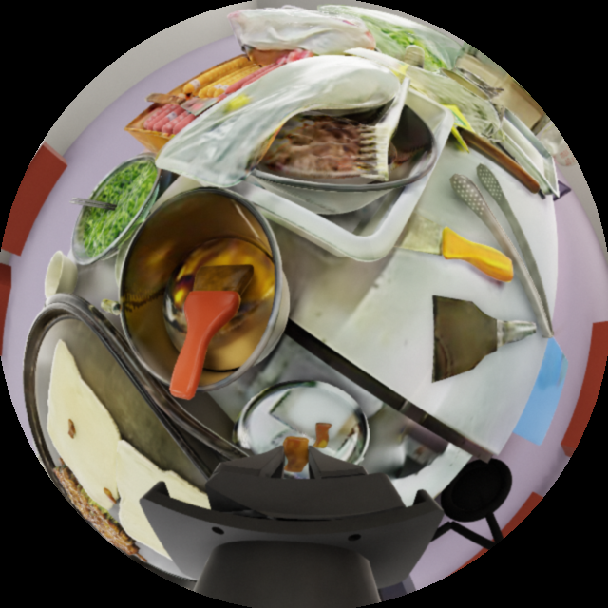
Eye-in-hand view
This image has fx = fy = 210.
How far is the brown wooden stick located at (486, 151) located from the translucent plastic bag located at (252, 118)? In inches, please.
17.1
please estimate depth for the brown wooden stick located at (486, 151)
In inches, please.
8.7
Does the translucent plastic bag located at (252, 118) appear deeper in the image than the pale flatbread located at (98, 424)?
no
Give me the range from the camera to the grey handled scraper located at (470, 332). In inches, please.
7.5
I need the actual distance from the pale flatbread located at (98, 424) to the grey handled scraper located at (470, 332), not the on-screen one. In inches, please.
18.8
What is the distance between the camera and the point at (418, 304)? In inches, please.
8.1
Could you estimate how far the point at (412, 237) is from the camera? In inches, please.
8.4
